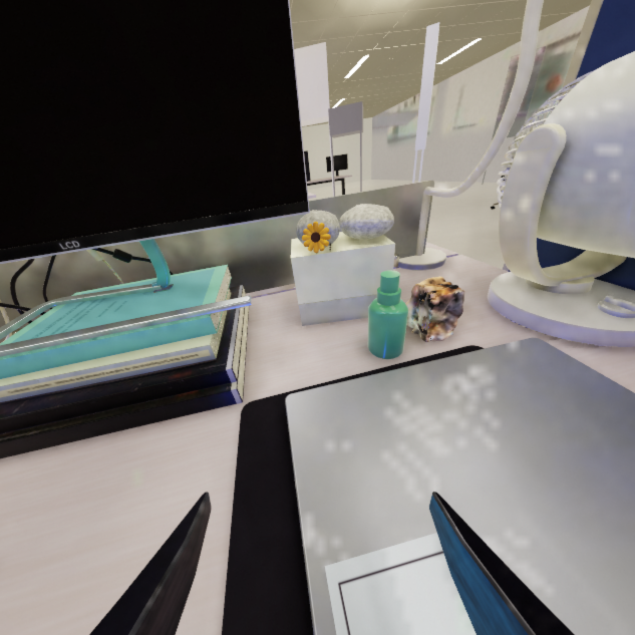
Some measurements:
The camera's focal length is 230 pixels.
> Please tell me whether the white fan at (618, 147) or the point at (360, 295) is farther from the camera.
the point at (360, 295)
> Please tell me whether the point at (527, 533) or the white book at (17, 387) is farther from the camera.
the white book at (17, 387)
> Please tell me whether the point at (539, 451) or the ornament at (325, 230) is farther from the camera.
the ornament at (325, 230)
